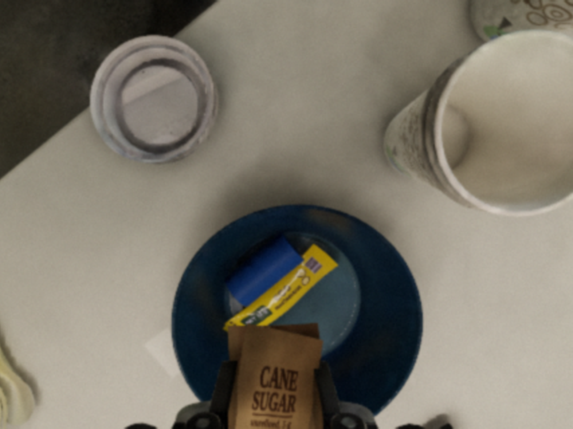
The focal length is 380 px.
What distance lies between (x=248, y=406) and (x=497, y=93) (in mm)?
236

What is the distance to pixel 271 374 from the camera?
160 mm

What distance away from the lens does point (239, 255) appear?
1.043 feet

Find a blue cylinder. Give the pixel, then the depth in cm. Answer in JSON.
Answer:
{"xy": [271, 270], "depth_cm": 29.5}

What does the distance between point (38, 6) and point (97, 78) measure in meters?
1.106

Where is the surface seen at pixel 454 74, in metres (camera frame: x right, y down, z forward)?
(0.079, -0.066, 0.184)

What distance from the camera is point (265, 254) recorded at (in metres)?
0.298

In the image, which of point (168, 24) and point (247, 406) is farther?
point (168, 24)

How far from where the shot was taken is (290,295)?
12.63 inches

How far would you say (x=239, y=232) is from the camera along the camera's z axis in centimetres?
27.4

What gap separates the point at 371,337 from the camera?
0.314 m

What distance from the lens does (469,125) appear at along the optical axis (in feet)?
0.968

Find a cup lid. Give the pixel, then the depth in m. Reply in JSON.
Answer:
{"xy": [134, 115], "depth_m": 0.291}

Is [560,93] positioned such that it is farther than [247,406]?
Yes

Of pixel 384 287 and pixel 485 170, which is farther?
pixel 384 287

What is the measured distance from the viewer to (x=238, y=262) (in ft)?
1.058

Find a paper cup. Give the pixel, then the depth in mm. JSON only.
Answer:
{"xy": [514, 133], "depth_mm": 253}

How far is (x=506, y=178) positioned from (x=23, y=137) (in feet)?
4.261

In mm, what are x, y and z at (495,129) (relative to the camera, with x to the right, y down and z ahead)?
(144, -59, 269)

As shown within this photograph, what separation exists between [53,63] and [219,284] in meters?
1.129
